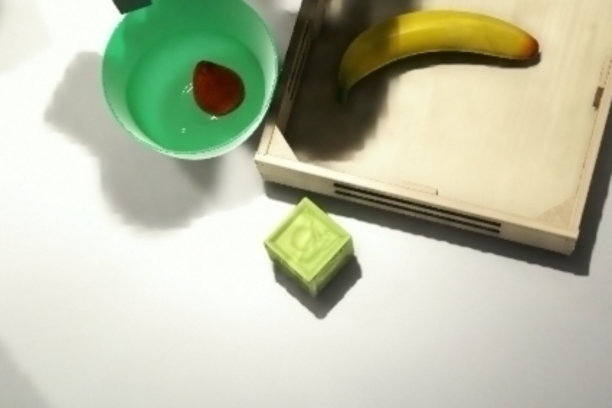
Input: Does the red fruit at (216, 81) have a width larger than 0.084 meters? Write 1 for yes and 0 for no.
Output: 0
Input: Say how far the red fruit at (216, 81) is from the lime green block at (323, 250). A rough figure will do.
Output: 0.2 meters
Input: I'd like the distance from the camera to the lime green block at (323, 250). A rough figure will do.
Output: 1.3 meters
